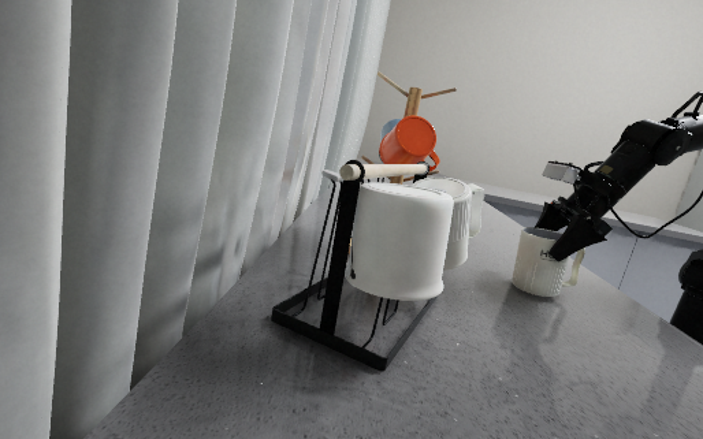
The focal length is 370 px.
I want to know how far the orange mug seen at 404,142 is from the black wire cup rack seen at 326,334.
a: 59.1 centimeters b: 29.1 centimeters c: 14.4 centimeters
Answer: b
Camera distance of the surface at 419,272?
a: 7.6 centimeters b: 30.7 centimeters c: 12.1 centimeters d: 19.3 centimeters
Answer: b
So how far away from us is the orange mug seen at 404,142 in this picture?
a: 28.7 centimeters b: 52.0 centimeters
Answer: b
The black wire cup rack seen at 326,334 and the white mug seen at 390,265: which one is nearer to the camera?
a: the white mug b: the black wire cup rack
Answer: a
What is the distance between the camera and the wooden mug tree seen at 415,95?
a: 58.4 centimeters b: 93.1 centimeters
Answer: a
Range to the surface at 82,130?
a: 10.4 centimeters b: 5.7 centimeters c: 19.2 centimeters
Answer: c
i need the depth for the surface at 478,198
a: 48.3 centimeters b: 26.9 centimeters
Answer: a
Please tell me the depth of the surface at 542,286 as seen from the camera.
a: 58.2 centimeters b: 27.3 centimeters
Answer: a
